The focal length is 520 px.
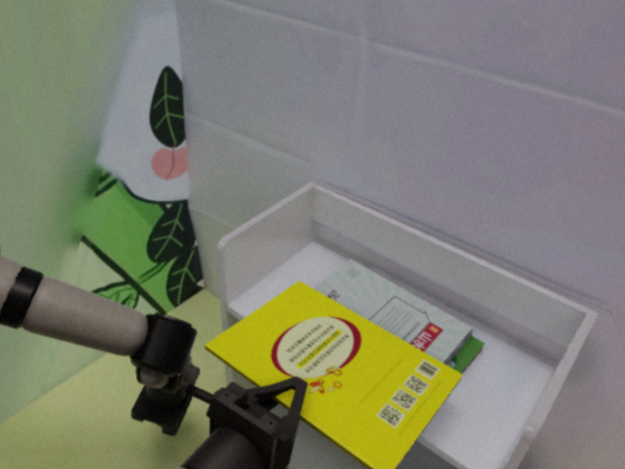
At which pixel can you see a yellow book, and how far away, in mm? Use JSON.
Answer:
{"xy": [360, 370], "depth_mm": 536}

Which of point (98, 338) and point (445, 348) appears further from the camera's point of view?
point (445, 348)

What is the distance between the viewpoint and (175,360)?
1.885 feet

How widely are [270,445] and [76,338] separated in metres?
0.263

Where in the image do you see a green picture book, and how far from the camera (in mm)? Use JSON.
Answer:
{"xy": [474, 347], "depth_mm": 638}

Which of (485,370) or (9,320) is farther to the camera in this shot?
(485,370)

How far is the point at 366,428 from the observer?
47.5 cm

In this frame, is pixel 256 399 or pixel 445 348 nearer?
pixel 256 399

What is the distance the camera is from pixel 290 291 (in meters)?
0.632

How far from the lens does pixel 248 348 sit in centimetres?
54.2

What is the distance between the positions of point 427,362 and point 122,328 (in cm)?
33.4

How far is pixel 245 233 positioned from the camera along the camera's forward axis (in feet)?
2.143

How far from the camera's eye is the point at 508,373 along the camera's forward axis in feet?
2.041

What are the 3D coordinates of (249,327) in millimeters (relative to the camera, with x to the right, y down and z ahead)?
(-71, 103, 569)

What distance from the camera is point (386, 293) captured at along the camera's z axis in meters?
0.686

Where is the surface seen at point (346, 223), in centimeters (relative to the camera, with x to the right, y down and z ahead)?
(4.8, -1.5, 72.9)

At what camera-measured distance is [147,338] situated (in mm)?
572

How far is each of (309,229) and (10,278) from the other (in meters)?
0.407

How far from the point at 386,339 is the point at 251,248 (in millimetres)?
215
